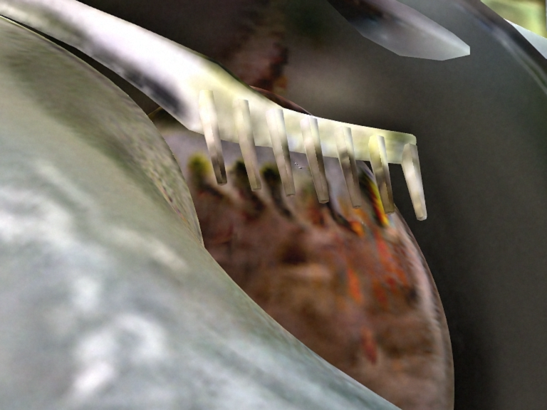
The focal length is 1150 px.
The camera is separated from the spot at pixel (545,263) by 31 cm.
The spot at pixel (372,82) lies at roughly 35 cm from the camera.
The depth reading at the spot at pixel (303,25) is 34 cm.
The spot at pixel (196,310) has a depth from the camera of 26 cm.
